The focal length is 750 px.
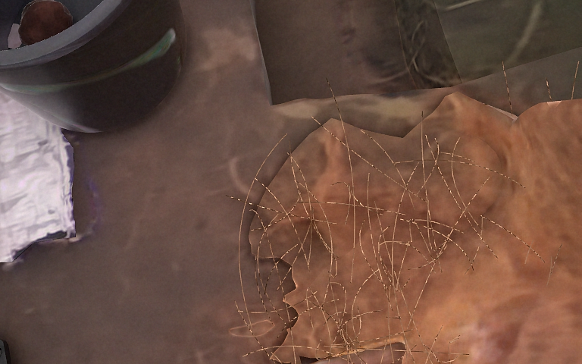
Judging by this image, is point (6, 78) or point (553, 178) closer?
point (6, 78)

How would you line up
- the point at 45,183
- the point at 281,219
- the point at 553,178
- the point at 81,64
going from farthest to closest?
1. the point at 45,183
2. the point at 281,219
3. the point at 553,178
4. the point at 81,64

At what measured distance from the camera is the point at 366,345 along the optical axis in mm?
724

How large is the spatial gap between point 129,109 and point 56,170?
4.27 inches

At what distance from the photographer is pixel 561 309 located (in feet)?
2.257

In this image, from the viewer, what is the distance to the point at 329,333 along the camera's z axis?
0.707 m

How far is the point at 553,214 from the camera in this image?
0.708m

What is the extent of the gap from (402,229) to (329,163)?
10.2cm

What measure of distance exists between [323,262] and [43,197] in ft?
1.010

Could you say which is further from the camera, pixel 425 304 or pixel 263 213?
pixel 263 213

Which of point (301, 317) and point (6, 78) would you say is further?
point (301, 317)

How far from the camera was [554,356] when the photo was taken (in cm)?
66.0

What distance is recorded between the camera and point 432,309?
71.4 cm

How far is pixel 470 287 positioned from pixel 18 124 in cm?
51.6

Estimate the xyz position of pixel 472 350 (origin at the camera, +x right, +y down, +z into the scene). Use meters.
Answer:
(0.168, 0.156, 0.692)

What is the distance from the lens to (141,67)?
72.8 centimetres

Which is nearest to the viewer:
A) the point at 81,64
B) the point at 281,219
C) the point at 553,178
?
the point at 81,64

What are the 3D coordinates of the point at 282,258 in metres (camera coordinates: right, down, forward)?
(-0.009, 0.078, 0.761)

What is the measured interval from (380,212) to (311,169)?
85 millimetres

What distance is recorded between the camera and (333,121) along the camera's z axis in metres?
0.800

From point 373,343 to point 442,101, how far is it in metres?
0.263

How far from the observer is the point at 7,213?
2.635 ft

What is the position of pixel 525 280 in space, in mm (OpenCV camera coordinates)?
(221, 93, 704)
